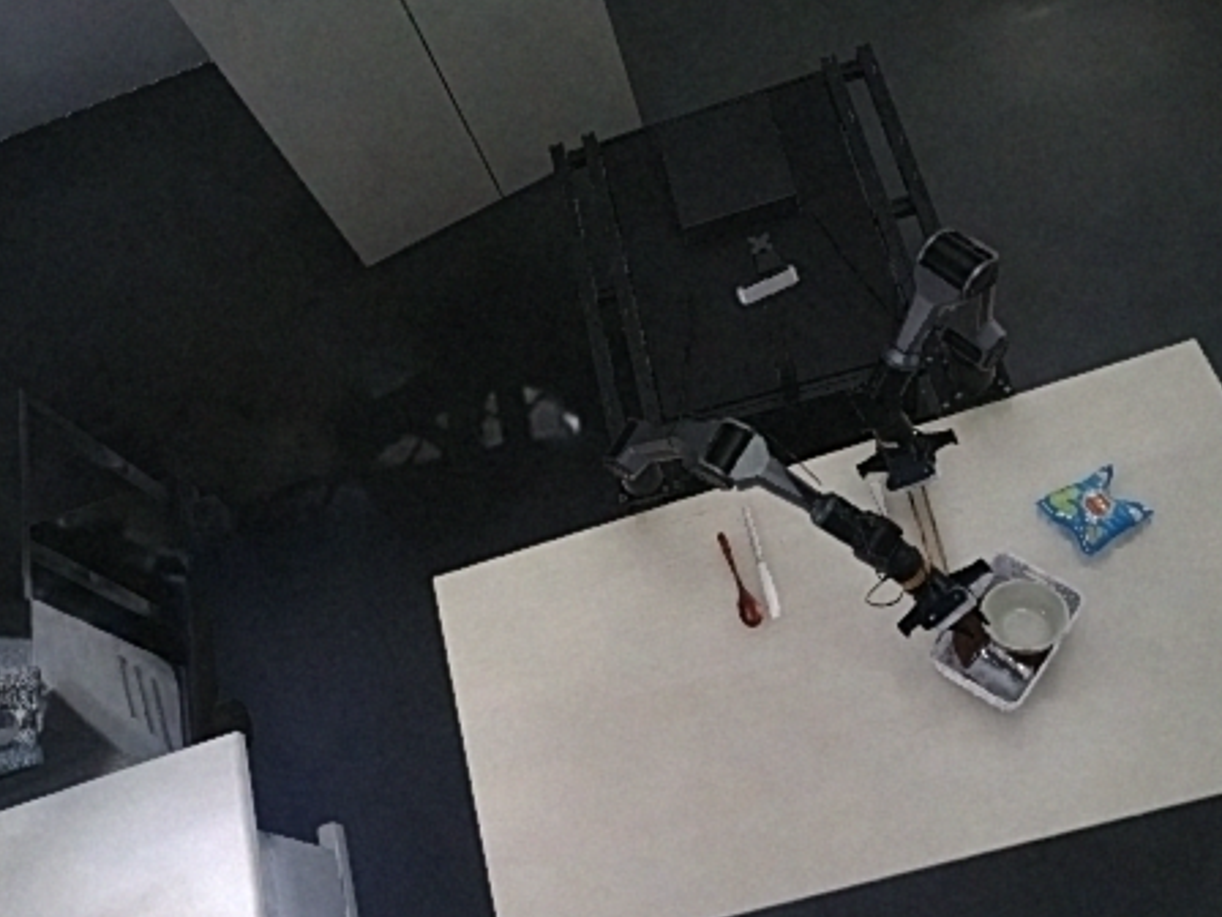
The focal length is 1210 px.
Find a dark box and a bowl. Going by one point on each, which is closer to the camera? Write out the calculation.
Dark box: pixel (737, 173), depth ≈ 239.0 cm
Bowl: pixel (1021, 615), depth ≈ 191.6 cm
Compare the depths: 191.6 < 239.0
Closer to the camera: bowl
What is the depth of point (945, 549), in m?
2.026
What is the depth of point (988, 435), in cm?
208.3
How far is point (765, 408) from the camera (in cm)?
225.3
